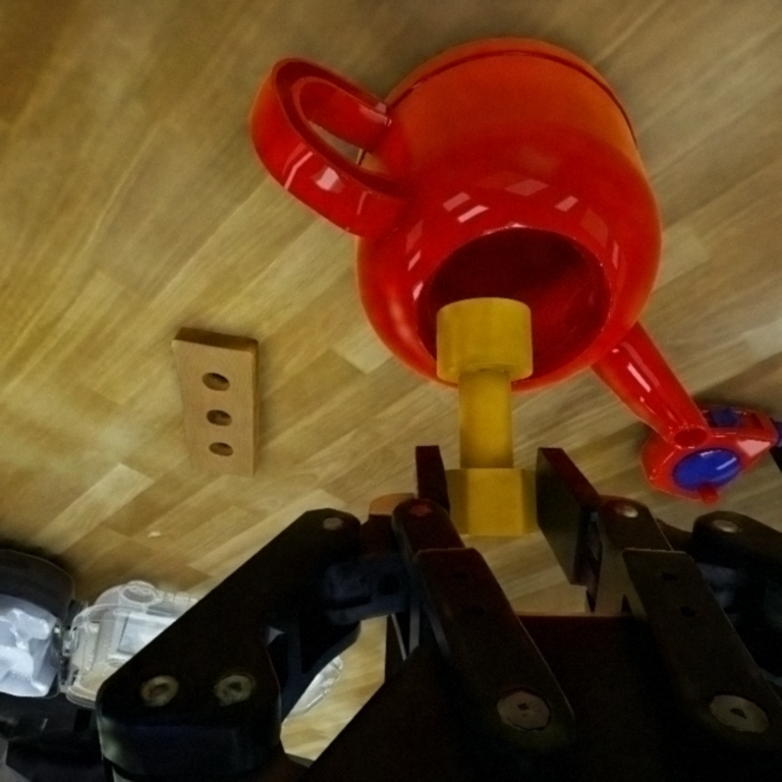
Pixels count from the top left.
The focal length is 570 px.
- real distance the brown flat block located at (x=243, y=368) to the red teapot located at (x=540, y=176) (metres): 0.194
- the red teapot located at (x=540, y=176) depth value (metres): 0.150
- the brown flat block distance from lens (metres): 0.299
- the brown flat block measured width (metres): 0.042
